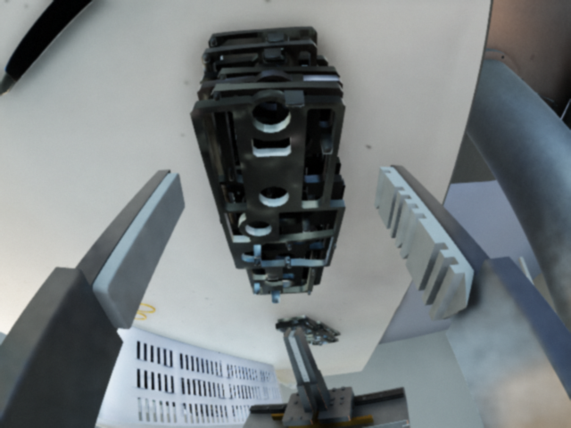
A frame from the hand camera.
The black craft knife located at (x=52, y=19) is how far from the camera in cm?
5.8 centimeters

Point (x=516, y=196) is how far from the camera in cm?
32.8 centimeters

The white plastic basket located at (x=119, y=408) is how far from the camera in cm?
24.7 centimeters

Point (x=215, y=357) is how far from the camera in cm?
45.0 centimeters

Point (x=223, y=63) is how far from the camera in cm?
8.1 centimeters

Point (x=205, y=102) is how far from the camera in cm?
6.8 centimeters

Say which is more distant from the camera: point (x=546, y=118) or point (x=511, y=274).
point (x=546, y=118)

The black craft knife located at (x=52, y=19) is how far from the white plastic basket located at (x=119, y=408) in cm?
36.1 centimeters

